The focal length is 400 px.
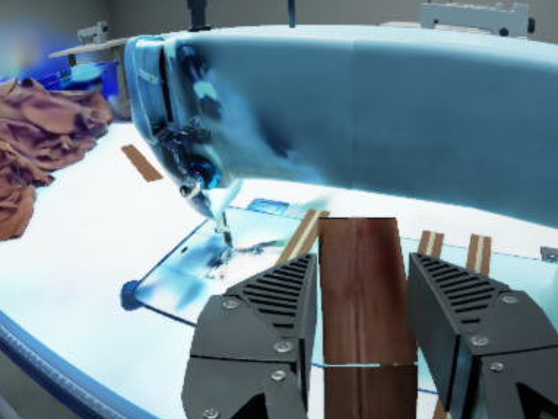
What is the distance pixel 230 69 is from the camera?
0.721ft

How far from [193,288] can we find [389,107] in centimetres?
24.2

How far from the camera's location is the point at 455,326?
8.8cm

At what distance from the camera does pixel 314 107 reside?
209mm

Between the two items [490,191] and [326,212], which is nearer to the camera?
[490,191]

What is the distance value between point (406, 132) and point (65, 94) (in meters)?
0.846

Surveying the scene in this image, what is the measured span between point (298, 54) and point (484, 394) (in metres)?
0.185

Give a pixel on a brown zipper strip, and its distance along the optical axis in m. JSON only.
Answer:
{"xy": [364, 408], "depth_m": 0.132}

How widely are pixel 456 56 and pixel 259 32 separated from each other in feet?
0.356

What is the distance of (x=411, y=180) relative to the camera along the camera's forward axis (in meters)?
0.205

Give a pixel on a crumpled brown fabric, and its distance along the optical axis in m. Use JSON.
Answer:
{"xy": [79, 143], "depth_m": 0.693}

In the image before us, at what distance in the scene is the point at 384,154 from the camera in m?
0.205

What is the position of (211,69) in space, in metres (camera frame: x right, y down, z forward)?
(-0.042, -0.083, 0.225)

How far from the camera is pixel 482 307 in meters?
0.097

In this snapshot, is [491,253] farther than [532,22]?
No

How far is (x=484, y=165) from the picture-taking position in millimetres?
182

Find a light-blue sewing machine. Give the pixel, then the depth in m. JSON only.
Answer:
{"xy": [183, 263], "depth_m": 0.384}

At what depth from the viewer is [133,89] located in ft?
0.749

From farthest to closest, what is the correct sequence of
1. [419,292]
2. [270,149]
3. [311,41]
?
[270,149] > [311,41] > [419,292]

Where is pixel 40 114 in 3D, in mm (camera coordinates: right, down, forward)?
(-471, -177, 666)
